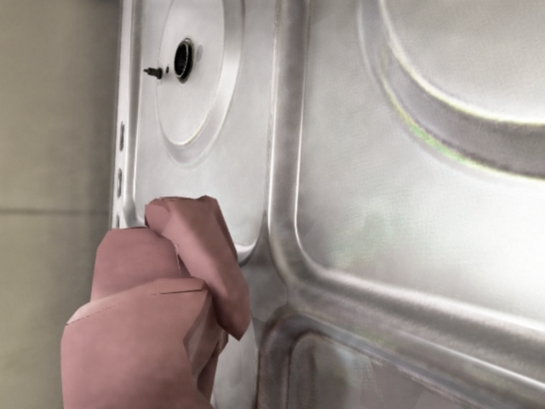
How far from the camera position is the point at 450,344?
0.369ft

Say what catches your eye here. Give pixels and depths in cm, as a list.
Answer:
- pink cloth (147, 342): 14.1 cm
- steel gas stove (385, 323): 13.0 cm

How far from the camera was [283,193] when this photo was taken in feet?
0.600

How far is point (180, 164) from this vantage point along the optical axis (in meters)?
0.295

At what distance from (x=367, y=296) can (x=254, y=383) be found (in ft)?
0.253

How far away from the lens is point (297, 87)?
0.595 ft

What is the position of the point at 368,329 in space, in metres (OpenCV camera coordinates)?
(0.030, 0.039, 0.135)

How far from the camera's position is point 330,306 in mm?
150

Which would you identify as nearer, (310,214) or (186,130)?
(310,214)

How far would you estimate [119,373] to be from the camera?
13.4cm

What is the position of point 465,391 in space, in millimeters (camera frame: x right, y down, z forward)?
(51, 49, 114)

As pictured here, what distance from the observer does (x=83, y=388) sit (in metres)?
0.132

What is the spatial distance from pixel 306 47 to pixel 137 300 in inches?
4.76

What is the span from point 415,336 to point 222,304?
74 millimetres

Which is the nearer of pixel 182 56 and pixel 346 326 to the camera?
pixel 346 326

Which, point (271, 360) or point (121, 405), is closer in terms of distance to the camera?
point (121, 405)

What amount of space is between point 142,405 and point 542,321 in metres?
0.114

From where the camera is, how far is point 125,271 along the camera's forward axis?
0.598 feet
